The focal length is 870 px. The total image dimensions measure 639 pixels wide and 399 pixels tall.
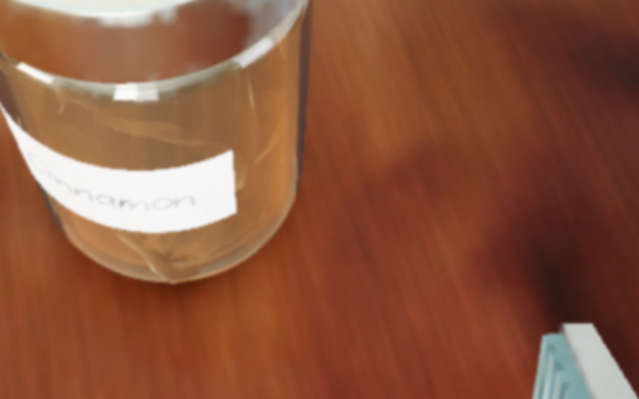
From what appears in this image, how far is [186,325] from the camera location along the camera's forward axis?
0.781 ft

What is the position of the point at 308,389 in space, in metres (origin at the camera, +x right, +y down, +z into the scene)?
(-0.003, 0.051, 0.231)

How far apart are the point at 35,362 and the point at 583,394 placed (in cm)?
15.9

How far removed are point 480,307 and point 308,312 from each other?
1.92 inches

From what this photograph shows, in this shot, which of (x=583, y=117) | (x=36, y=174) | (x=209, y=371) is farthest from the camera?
(x=583, y=117)

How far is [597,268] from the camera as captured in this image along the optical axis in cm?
25.3

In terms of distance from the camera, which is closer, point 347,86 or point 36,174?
point 36,174

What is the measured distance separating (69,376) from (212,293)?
4.4 cm

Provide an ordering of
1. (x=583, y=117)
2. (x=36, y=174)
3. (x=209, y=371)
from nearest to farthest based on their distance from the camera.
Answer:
(x=36, y=174) < (x=209, y=371) < (x=583, y=117)

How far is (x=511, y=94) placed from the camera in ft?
0.93

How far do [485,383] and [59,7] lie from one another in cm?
15.1

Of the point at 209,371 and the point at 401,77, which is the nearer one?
the point at 209,371

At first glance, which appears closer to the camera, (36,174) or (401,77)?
(36,174)

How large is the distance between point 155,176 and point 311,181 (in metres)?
0.08

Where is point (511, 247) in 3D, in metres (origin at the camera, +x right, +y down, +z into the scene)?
(0.056, 0.014, 0.255)

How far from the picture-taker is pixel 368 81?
28.2 centimetres

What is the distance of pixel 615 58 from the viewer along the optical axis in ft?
0.96

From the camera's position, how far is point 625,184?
26.8 cm

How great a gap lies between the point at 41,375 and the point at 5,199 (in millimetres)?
56

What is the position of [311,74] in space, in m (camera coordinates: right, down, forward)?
(-0.003, -0.041, 0.282)

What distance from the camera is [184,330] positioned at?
237mm

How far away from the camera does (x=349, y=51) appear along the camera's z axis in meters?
0.29

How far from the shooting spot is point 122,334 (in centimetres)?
23.6
